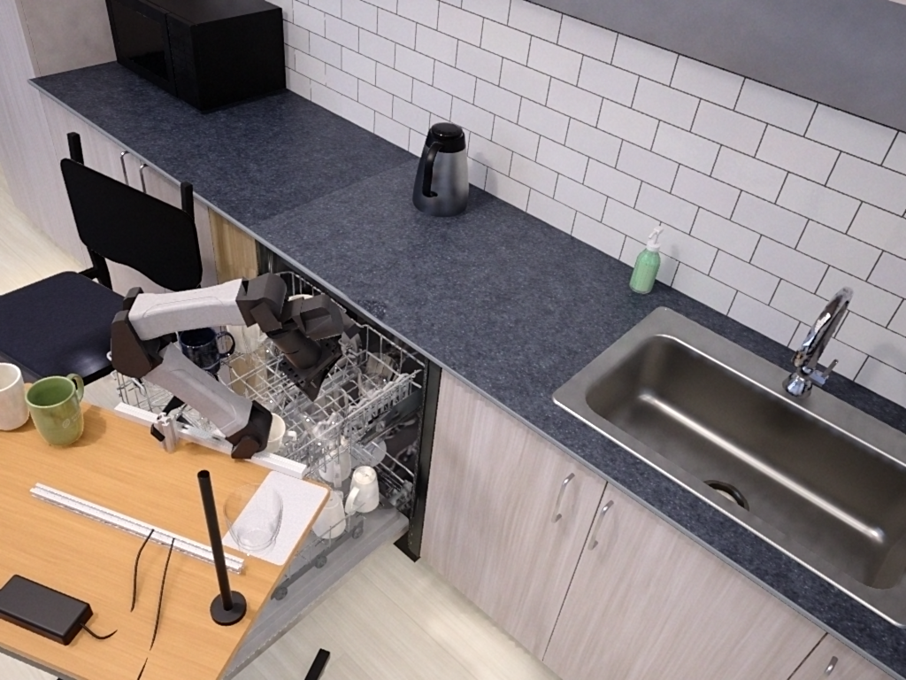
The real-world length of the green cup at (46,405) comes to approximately 13 centimetres.
